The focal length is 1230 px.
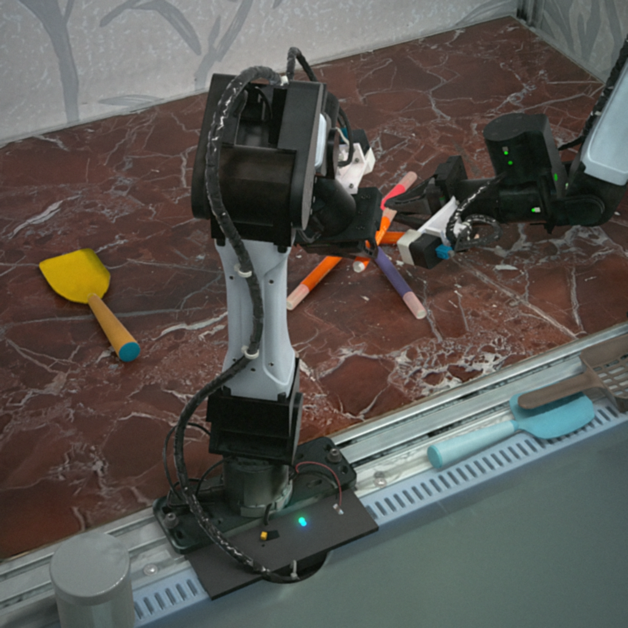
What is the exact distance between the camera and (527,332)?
1.458 metres

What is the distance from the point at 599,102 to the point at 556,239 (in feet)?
0.982

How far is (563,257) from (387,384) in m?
0.334

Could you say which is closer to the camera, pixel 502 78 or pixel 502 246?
pixel 502 246

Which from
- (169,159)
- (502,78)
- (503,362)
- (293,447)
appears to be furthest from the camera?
(502,78)

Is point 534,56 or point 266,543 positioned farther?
point 534,56

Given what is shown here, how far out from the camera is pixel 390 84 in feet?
6.168

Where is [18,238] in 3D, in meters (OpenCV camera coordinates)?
(-0.376, -0.097, 1.571)

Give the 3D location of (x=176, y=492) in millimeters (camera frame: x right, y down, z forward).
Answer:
(-132, 172, 1192)

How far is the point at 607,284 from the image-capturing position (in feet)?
5.018

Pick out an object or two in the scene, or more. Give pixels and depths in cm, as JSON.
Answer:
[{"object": "orange pen", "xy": [310, 279], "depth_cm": 149.9}, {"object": "brown plastic litter scoop", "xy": [587, 356], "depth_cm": 139.6}, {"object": "yellow toy shovel", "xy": [91, 279], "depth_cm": 150.9}, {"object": "purple pen", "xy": [387, 265], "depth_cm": 152.4}]

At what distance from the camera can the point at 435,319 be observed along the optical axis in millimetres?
1472

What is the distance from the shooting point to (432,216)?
1.489m

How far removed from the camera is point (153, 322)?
1.457 meters

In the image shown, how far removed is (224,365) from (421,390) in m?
0.319

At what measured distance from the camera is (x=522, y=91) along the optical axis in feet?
6.148

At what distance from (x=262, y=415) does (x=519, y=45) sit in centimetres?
105.3

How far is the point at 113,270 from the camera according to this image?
152.7cm
